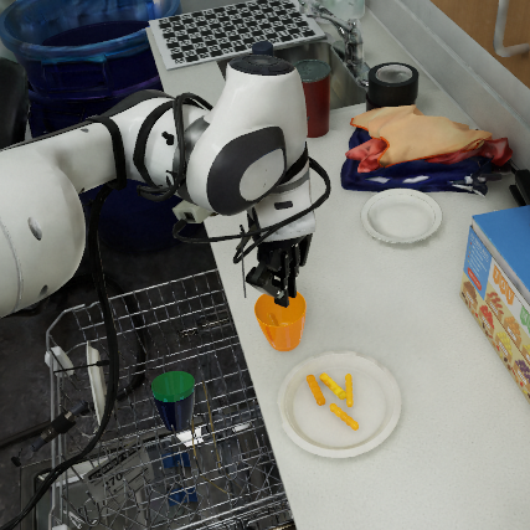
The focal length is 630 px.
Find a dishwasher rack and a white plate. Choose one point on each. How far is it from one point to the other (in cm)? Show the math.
Dishwasher rack: pixel (113, 482), depth ~ 130.2 cm
White plate: pixel (426, 216), depth ~ 118.7 cm
Gap across the image ~ 83.5 cm
Depth gap = 130.2 - 118.7 = 11.5 cm
Straight-line distance = sqrt(gap across the image**2 + depth gap**2) = sqrt(83.5**2 + 11.5**2) = 84.3 cm
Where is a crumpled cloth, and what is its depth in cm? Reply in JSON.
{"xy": [499, 144], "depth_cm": 125.3}
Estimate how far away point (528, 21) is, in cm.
52.5
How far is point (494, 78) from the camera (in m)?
1.298
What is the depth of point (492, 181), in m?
1.259
